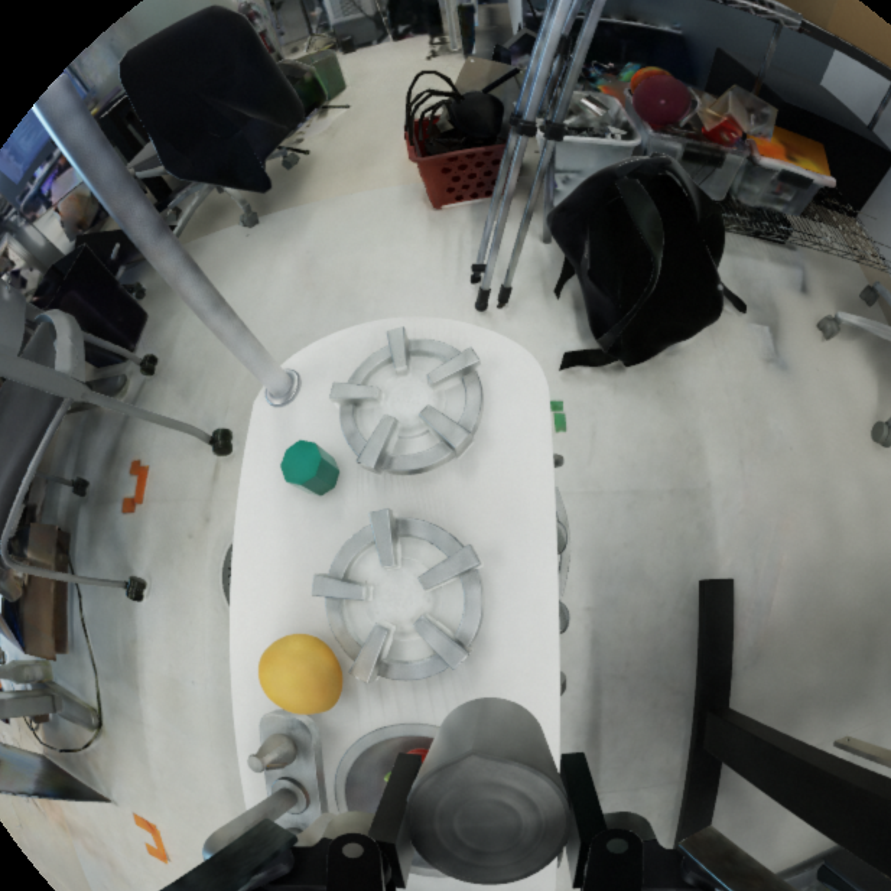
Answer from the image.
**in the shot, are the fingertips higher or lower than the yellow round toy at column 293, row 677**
Lower

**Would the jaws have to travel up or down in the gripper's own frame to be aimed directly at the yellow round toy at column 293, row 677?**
down

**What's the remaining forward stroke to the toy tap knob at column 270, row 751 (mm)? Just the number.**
134

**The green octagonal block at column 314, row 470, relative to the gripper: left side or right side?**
left

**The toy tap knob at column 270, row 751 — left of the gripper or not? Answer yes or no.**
Yes

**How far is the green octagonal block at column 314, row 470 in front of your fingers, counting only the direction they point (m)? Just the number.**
0.204

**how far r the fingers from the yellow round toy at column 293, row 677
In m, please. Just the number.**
0.206

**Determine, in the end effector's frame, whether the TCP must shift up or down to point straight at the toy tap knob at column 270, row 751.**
down

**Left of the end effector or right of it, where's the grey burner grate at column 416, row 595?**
left

